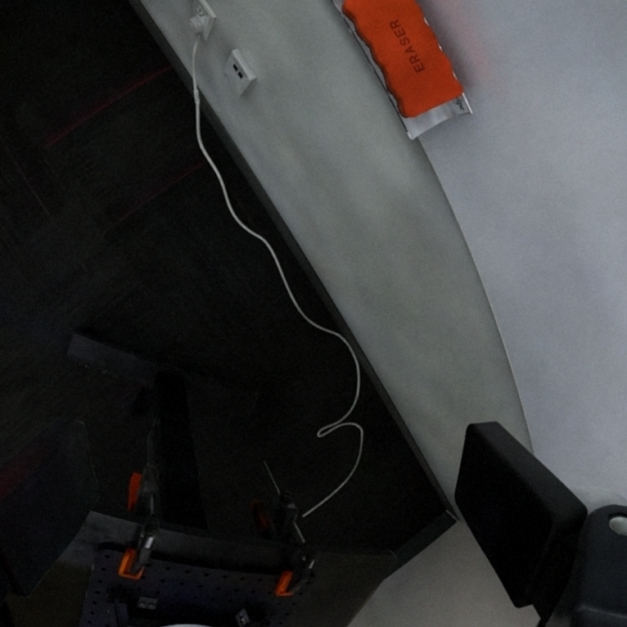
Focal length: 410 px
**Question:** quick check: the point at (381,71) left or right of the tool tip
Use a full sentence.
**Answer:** The point at (381,71) is positioned to the gripper's right.

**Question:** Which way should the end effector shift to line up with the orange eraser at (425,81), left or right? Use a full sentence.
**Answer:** The orange eraser is positioned to the gripper's right.

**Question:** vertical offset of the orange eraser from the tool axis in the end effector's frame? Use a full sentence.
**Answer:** In the end effector frame, the vertical misalignment between the approach axis and the orange eraser is 0.180 m up.

